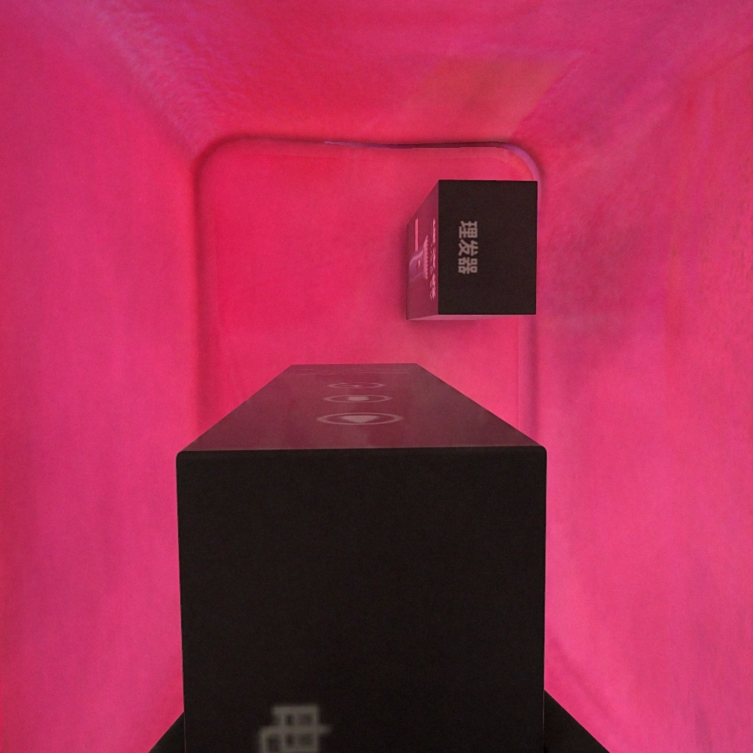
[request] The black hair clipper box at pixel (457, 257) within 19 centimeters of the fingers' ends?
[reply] Nope
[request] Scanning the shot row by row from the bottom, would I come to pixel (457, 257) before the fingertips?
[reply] Nope
